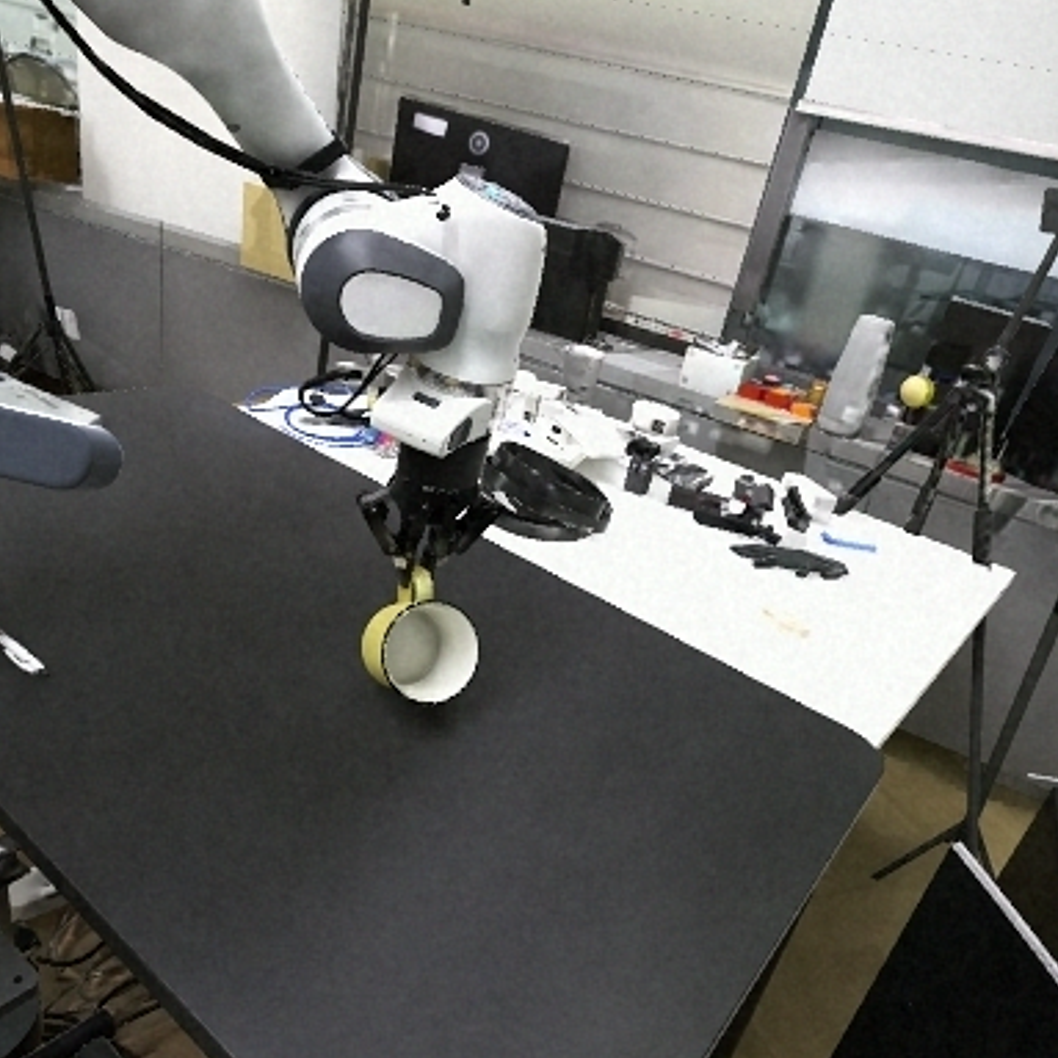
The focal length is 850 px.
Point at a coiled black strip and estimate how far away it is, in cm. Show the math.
Position in the image: (589, 504)
Endpoints: (494, 452), (604, 507)
Apparent size = √((604 - 494)² + (507 - 452)²) = 123 px
Actual size ≈ 19.3 cm
Distance from the camera = focal length · actual size / apparent size = 850 · 19.3 / 123 = 133.4 cm
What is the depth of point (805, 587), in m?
1.356
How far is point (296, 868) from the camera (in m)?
0.630
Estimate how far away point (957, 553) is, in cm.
165.5
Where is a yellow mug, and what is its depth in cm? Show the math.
Position in the image: (446, 645)
Endpoints: (384, 607), (463, 687)
Apparent size = √((463 - 384)² + (687 - 607)²) = 112 px
Actual size ≈ 10.8 cm
Distance from the camera = focal length · actual size / apparent size = 850 · 10.8 / 112 = 82.0 cm
